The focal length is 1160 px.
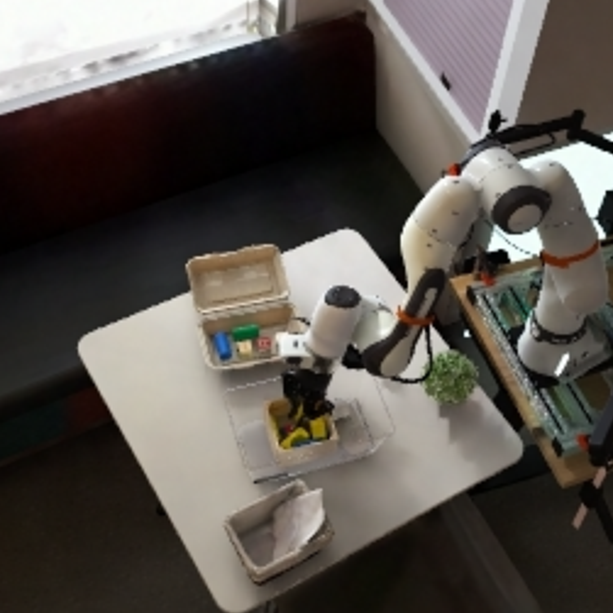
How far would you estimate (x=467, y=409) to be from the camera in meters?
2.650

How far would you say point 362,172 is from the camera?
3.438m

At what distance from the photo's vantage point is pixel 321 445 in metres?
2.509

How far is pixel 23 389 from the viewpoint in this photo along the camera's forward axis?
2936 millimetres

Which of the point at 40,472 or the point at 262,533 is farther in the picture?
the point at 40,472

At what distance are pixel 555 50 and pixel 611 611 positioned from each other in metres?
1.561

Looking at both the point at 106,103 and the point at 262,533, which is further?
the point at 106,103

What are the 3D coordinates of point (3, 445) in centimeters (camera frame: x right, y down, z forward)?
(-80.2, 36.5, 318.7)

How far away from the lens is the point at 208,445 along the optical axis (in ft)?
8.407

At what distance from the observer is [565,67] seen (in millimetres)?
3195

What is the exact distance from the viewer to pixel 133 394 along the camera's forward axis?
2.631 meters

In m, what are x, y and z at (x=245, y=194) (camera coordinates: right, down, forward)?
(-0.177, -0.327, 3.361)

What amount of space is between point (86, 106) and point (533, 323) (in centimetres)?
132.5

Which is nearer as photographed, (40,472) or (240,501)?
(240,501)

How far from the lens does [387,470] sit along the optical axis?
100.25 inches

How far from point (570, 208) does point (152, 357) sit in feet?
3.358

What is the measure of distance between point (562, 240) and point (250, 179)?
1.310m
